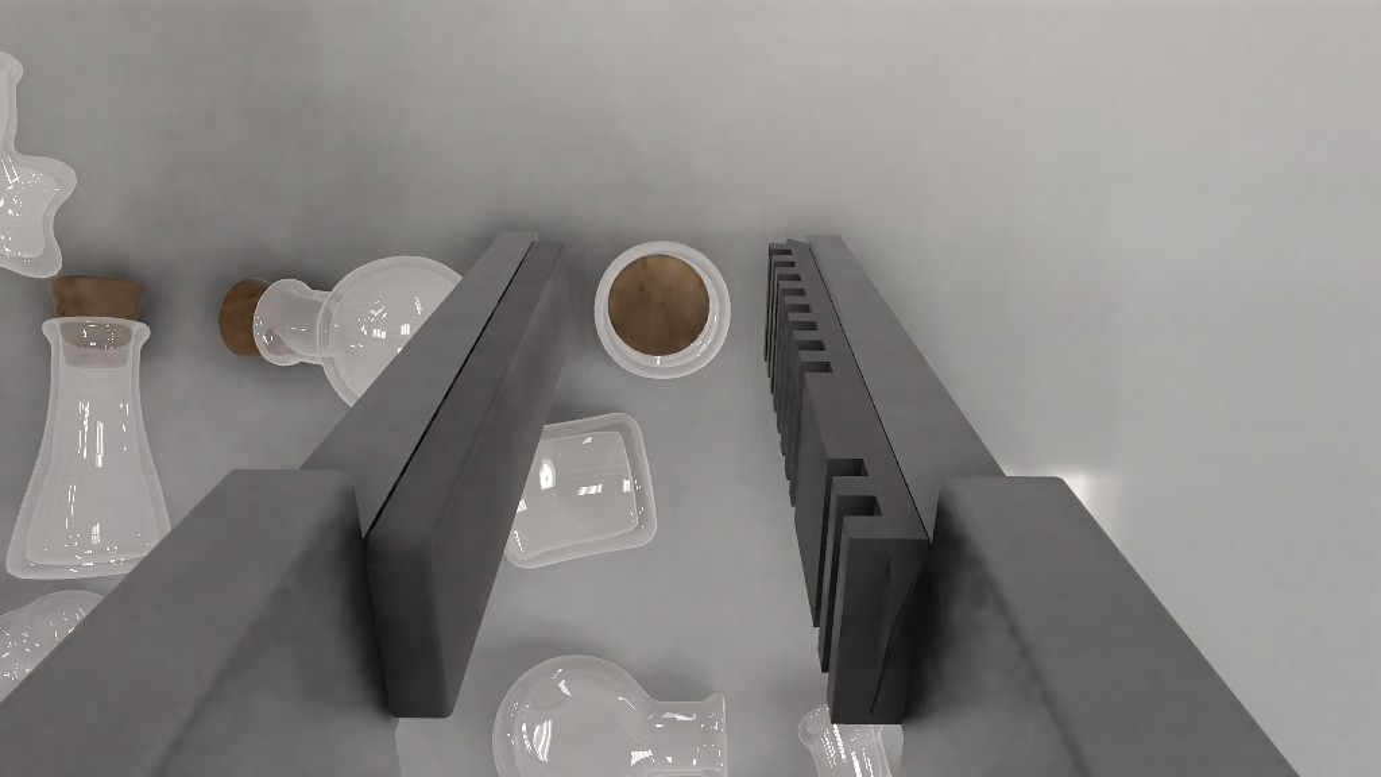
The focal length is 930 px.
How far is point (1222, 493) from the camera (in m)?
0.11
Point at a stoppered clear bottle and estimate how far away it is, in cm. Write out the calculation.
Location: (101, 430)
Edge pixels: (88, 317), (88, 577)
Span in the image = 577 - 317 = 260 px
Real span ≈ 2.8 cm
Depth = focal length · real span / span in the image = 930 · 2.8 / 260 = 10.0 cm
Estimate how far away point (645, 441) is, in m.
0.11
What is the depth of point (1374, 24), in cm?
10.9
